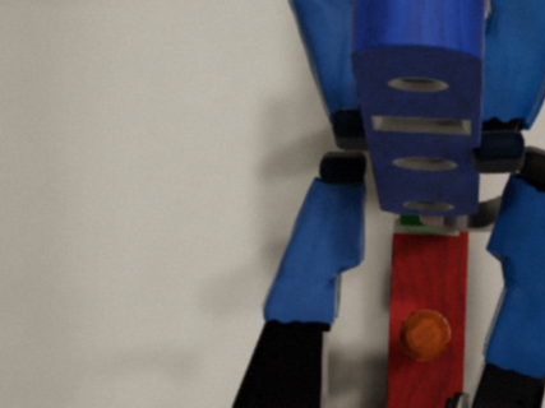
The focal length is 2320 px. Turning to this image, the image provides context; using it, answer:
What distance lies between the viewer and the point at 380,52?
1.355 ft

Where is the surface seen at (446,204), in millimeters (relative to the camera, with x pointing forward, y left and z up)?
(563, -42, 0)

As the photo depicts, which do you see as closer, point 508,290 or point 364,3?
point 364,3

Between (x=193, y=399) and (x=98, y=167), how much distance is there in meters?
0.082

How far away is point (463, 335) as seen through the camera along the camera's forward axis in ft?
2.404

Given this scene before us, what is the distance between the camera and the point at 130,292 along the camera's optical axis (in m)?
0.757

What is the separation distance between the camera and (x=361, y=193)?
528 millimetres

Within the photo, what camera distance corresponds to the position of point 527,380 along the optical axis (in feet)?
1.721

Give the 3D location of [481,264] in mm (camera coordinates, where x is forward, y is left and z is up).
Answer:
(748, -68, -20)

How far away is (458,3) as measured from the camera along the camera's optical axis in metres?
0.409

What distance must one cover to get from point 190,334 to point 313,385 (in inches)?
8.99

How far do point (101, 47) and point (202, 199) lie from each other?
0.060 metres

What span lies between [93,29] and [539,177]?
0.898 feet

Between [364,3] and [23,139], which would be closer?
[364,3]

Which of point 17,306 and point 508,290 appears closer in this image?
point 508,290

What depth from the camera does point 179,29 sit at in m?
0.759

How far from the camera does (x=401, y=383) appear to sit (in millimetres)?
734
